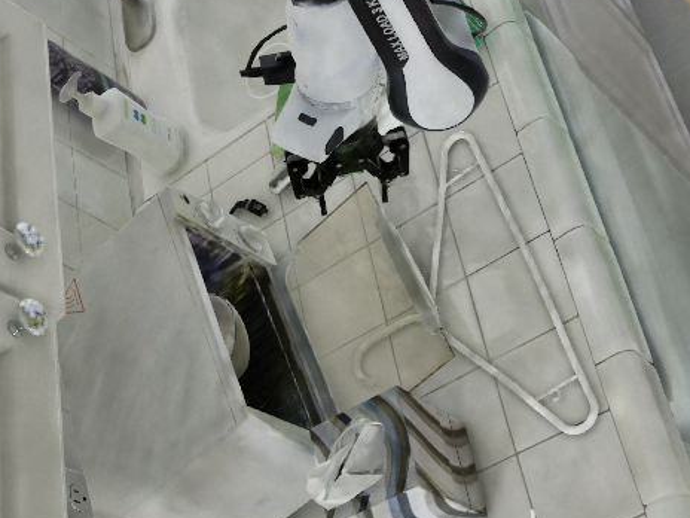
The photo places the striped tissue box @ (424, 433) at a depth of 1.26 metres.
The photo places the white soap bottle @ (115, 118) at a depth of 1.72 metres.
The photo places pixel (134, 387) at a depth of 1.38 metres.
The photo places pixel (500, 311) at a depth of 1.38 metres.
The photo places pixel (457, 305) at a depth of 1.42 metres.
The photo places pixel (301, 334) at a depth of 1.50 metres.
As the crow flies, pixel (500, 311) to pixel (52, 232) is 0.52 metres.
